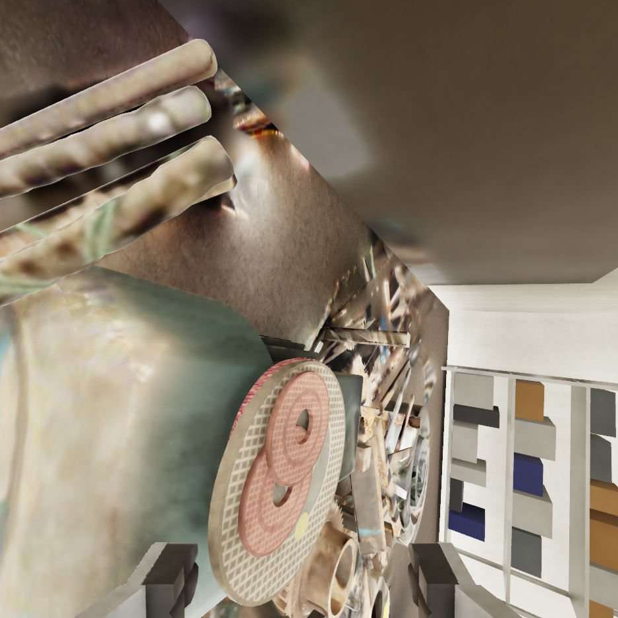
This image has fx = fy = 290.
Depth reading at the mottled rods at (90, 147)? about 9.4 cm
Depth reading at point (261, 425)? about 11.6 cm
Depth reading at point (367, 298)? about 96.6 cm
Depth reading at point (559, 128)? about 47.3 cm
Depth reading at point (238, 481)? about 10.6 cm
